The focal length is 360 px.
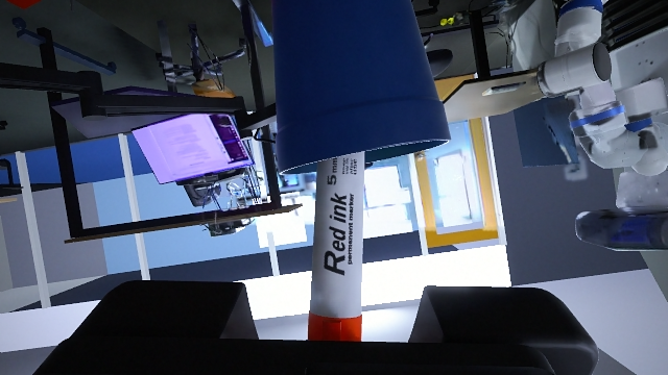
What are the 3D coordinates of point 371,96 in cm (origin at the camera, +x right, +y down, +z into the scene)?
(1.3, -3.1, 12.3)

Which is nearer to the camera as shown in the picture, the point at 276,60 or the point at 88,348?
the point at 88,348

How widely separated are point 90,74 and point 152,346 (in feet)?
1.770

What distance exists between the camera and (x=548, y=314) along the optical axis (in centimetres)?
4.8

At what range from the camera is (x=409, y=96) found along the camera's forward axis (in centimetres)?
12.7

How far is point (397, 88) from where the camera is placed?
12.5 cm

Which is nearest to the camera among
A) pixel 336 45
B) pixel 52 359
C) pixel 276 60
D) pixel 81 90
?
pixel 52 359

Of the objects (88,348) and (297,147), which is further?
(297,147)

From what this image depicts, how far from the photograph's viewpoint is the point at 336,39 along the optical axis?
0.126 meters

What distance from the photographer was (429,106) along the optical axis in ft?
0.428

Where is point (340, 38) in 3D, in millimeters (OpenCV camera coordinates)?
(2, -53, 126)

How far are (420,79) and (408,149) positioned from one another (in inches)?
2.18

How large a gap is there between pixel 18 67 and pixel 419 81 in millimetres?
485

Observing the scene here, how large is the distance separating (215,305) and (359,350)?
0.81 inches

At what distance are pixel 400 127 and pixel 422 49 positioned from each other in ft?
0.129

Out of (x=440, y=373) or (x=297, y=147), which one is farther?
(x=297, y=147)

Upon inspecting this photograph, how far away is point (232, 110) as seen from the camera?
1.913 feet

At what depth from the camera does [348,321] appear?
0.475ft

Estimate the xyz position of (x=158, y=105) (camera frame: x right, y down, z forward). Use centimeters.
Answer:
(-24.9, -11.6, 50.7)

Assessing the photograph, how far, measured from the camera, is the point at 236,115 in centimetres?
58.3

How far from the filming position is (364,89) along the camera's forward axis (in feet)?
0.404

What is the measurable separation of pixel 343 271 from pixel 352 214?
2.4cm

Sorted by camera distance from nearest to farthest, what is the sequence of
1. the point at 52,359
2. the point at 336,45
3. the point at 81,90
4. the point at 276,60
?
the point at 52,359
the point at 336,45
the point at 276,60
the point at 81,90
